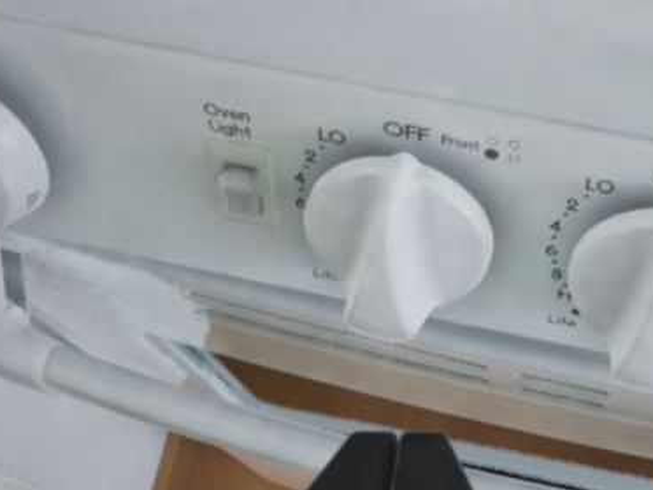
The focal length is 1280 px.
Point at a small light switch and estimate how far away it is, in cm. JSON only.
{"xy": [244, 187], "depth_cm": 34.4}
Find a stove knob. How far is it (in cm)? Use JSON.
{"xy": [638, 283], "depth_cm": 32.3}
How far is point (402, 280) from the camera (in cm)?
32.6
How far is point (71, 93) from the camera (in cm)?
34.0
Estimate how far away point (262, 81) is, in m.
0.32
